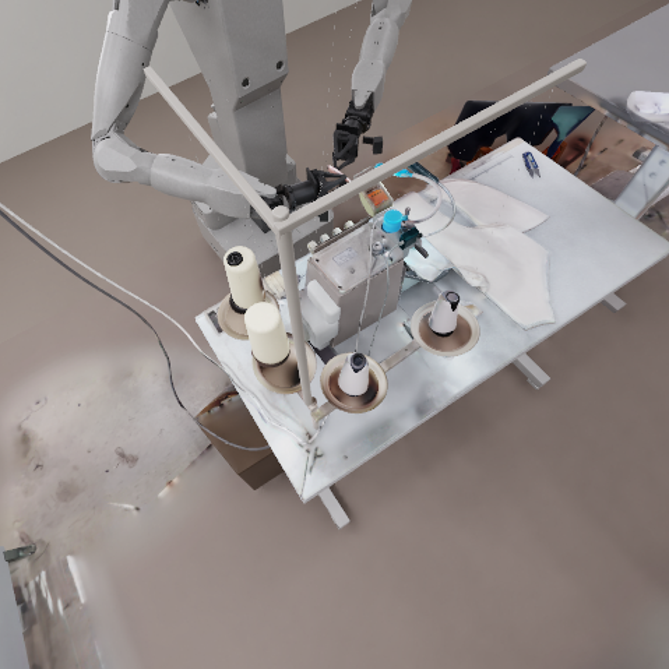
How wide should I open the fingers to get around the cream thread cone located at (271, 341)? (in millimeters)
Something like 67 mm.

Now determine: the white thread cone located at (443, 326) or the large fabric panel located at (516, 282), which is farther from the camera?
The large fabric panel lies farther out.

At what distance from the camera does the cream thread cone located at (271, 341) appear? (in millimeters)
Looks like 748 mm.

